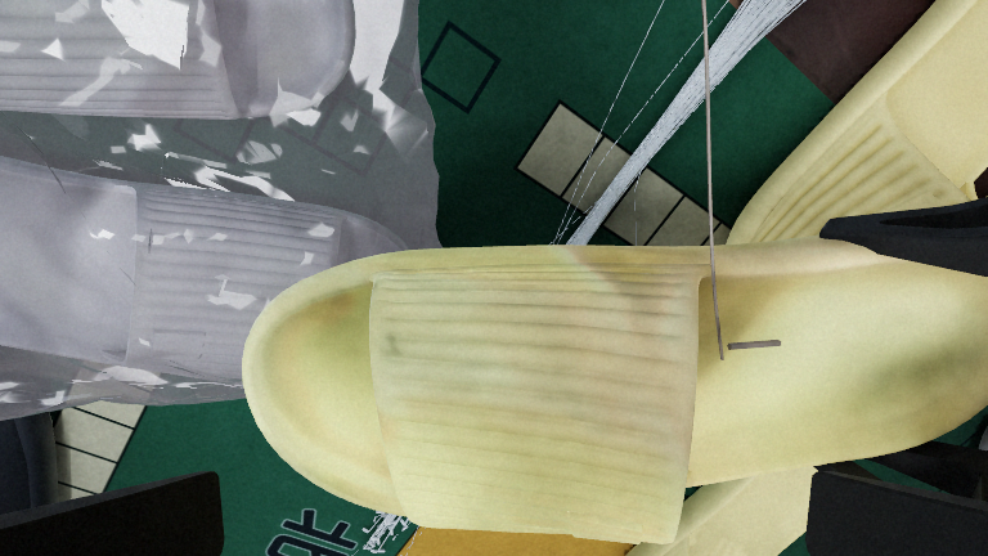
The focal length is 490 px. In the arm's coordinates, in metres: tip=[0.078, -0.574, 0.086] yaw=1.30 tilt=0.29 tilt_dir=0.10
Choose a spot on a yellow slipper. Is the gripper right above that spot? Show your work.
Yellow slipper: pixel (423, 377)
Where the gripper would land: (492, 380)
Error right in the picture ≈ -0.017 m
Error up in the picture ≈ -0.003 m
Picture right, in the arm's axes = (cos(yaw), sin(yaw)) = (cos(1.30), sin(1.30)) = (0.267, 0.964)
Picture up, in the arm's axes = (-sin(yaw), cos(yaw)) = (-0.964, 0.267)
Move = error right × picture right + error up × picture up = -0.017 × (0.267, 0.964) + (-0.003) × (-0.964, 0.267) = (-0.002, -0.017) m
Target = tip + move = (0.078, -0.574) + (-0.002, -0.017) = (0.076, -0.591) m
Length of the move = √((-0.002)² + (-0.017)²) = 0.017 m
Lined up (within 0.02 m)? 0.017 < 0.02, so yes
